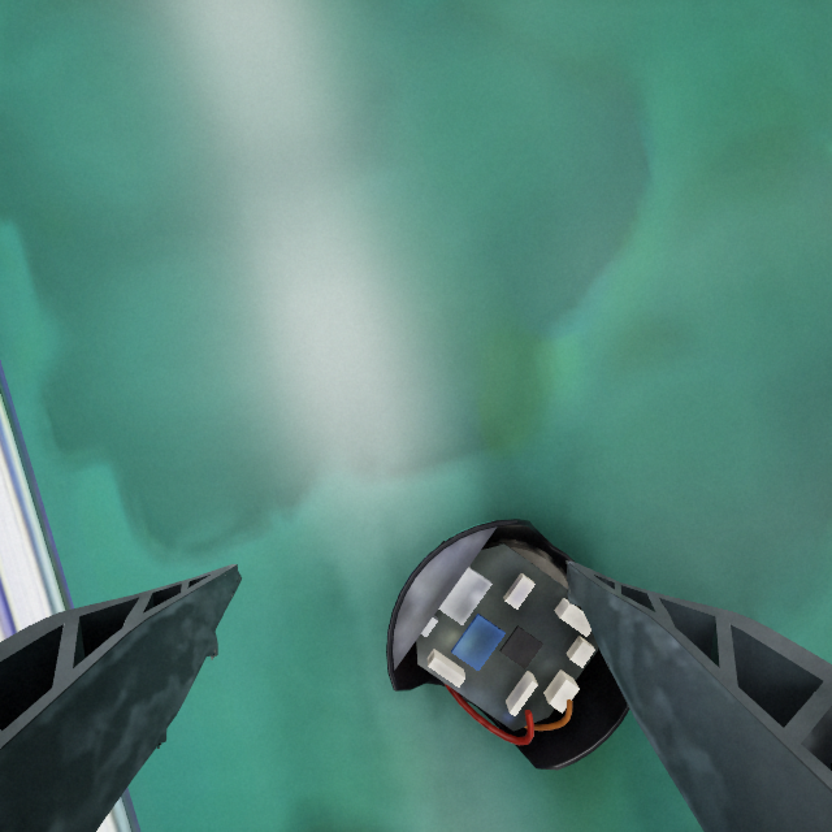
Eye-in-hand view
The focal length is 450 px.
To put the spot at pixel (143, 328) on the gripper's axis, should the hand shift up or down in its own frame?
Up

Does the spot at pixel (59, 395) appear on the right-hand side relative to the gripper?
No

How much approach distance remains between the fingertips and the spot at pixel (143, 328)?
Around 67 mm

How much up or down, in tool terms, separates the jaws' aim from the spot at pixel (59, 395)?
46 mm up

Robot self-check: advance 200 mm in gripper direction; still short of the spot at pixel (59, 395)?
No

